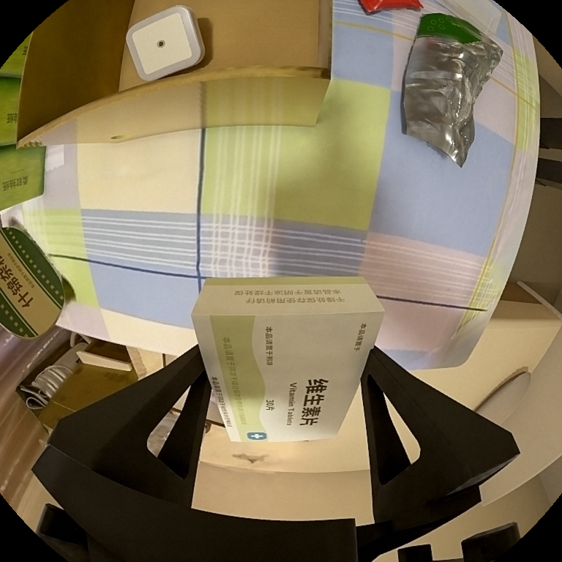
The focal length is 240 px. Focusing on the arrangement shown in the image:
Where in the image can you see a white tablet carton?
[279, 337]

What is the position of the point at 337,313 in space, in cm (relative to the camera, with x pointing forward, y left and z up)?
(8.2, -2.0, -1.1)

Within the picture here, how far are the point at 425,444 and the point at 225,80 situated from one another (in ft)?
0.464

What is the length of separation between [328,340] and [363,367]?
26 mm

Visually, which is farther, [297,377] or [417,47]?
[417,47]

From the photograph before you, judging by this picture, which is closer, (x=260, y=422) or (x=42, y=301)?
(x=260, y=422)

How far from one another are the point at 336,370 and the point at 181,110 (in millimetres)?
170

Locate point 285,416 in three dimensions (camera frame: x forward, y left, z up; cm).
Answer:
(11.7, -0.3, -7.3)

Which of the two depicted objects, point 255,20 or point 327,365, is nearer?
point 327,365

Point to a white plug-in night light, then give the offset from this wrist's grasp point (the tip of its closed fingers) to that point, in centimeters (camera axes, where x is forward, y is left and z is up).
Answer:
(166, 50), offset (1.5, 10.0, 22.8)

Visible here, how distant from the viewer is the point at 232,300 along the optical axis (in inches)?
3.46

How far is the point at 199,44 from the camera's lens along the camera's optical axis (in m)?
0.124

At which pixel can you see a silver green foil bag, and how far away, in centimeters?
(451,97), 12.2 centimeters

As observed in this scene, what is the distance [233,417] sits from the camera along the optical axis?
116 mm

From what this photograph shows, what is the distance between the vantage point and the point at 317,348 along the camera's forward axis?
3.55 inches

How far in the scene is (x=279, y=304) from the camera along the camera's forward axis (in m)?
0.086

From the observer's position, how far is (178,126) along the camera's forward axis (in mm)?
166

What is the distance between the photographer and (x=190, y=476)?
0.070m

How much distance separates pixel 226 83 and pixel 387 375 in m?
0.132

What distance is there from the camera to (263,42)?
0.143m
